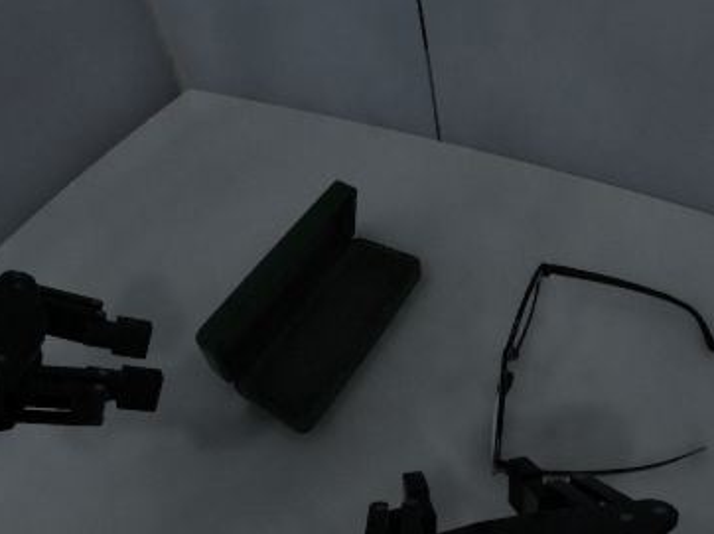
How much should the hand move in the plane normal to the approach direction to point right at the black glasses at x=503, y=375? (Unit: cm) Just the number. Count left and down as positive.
-4.5, -2.4

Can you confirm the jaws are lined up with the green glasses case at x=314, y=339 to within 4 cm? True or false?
False.

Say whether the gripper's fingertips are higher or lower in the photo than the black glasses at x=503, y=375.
Lower.

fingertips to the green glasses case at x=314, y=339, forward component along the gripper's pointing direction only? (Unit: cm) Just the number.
20.7

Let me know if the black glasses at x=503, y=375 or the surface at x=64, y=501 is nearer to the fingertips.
black glasses at x=503, y=375

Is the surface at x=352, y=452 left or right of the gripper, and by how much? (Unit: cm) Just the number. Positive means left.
4.0

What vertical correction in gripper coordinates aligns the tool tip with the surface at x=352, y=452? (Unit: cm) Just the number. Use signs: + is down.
3.4

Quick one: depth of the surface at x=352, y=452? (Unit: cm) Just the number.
31.1

